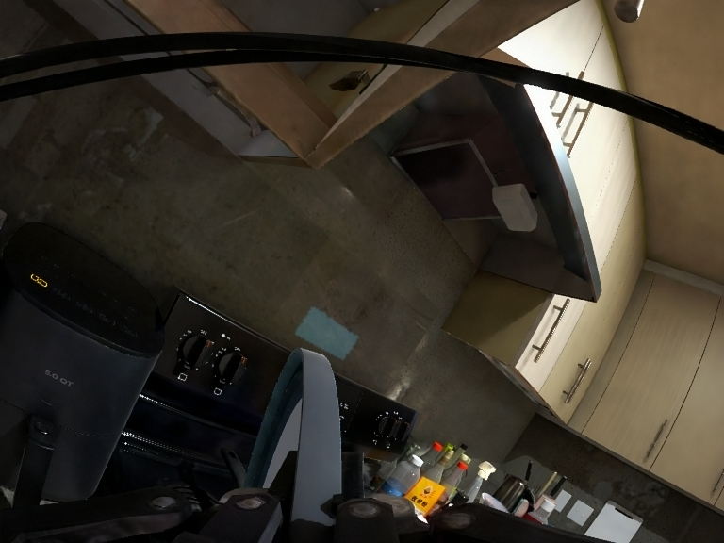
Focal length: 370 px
more distant: the black air fryer at (56, 369) or the surface at (141, 109): the surface at (141, 109)
less depth (the door at (644, 418) vs the surface at (483, 506)): the surface at (483, 506)
relative depth the surface at (362, 278) wrt the surface at (466, 31): 76.1 cm
estimated depth of the surface at (200, 498): 50.0 cm
